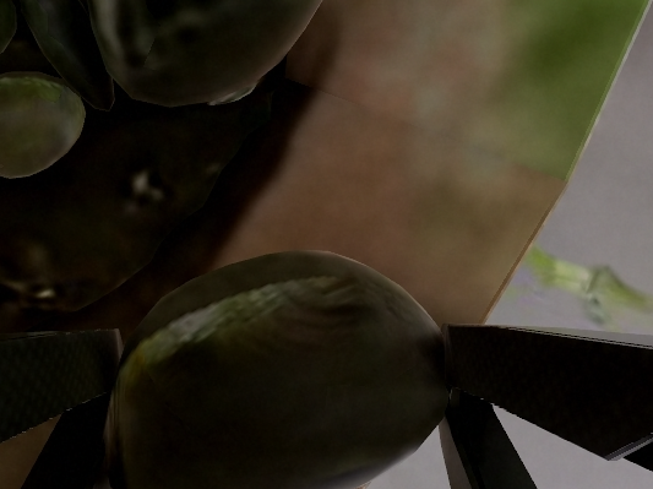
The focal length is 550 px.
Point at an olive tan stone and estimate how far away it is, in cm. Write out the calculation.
Location: (10, 114)
Edges: (20, 72), (20, 177)
Span in pixels = 177 - 72 = 105 px
True span ≈ 1.8 cm
Distance = focal length × true span / span in pixels = 550 × 1.8 / 105 = 9.4 cm
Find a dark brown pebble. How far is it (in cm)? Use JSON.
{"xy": [235, 432], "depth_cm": 6.5}
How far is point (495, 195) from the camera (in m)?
0.117
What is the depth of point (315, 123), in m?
0.143
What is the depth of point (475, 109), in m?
0.119
